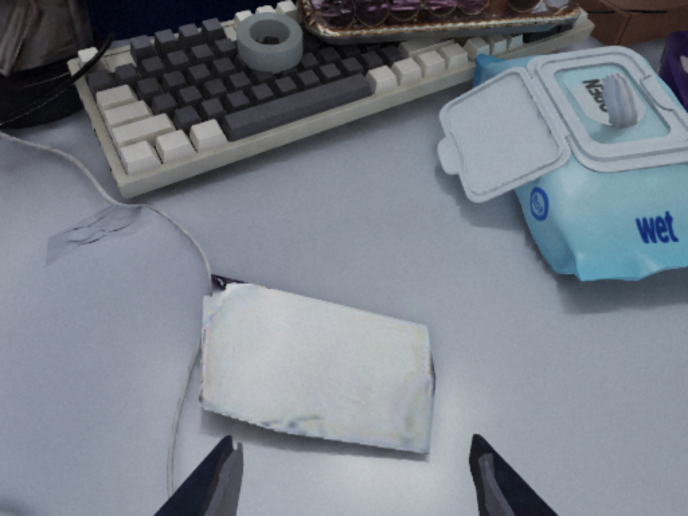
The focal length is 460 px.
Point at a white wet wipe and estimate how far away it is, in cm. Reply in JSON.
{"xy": [621, 88], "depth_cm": 25.9}
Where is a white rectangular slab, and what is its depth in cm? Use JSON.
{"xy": [268, 374], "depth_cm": 21.5}
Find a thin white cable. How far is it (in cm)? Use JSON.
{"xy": [187, 382], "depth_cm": 22.2}
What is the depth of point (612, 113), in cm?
27.7
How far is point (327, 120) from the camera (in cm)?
34.5
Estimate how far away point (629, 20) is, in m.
0.456
